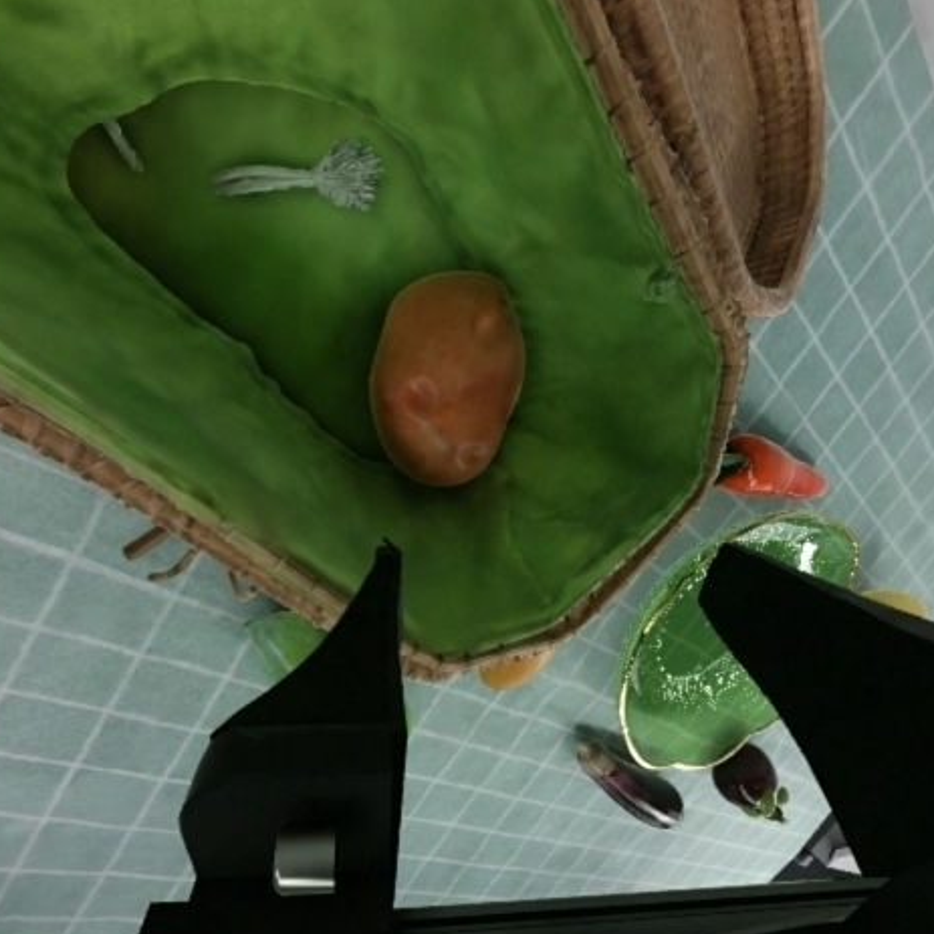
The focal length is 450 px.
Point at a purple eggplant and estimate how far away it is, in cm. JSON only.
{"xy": [636, 799], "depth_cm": 39.5}
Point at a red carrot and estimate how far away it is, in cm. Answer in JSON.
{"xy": [761, 462], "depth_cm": 29.7}
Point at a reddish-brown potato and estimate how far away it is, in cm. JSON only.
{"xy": [452, 382], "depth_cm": 17.6}
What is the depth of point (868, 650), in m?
0.09
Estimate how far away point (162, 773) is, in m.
0.27
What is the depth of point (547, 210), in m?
0.15
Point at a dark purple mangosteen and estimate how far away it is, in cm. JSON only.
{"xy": [739, 771], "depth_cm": 45.5}
